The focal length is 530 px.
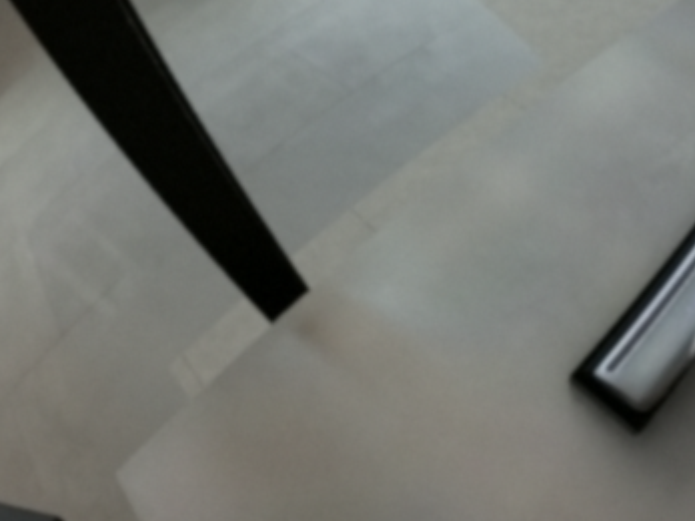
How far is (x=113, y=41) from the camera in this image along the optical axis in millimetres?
292

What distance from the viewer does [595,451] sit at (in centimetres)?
27.9

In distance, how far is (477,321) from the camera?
0.34 metres

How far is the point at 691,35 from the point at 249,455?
0.56 m

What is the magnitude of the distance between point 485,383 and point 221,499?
0.630ft

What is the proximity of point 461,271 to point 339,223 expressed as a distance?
3.570 feet

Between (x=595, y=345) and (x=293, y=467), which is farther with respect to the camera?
(x=293, y=467)

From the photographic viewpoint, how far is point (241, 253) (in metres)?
0.49

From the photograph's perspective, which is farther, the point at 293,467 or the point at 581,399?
the point at 293,467

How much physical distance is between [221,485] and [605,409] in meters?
0.25

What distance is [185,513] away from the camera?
32.6 centimetres

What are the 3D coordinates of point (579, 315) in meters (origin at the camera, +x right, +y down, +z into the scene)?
(0.152, 0.035, 0.325)

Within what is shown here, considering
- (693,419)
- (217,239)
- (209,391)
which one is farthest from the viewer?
(217,239)

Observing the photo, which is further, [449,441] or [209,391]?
[209,391]

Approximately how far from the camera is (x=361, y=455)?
1.040ft

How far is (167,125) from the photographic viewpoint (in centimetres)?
35.7

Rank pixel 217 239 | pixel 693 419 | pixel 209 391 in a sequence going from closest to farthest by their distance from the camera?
pixel 693 419, pixel 209 391, pixel 217 239

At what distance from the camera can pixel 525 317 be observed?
1.097 ft

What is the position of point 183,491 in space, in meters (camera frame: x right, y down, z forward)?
(-0.119, 0.155, 0.334)

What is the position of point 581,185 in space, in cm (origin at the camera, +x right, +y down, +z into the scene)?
(17.6, -6.0, 37.5)

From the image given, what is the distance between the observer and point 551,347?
0.32 metres

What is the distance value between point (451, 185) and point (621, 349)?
188 mm

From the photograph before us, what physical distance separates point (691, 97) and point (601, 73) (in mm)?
88
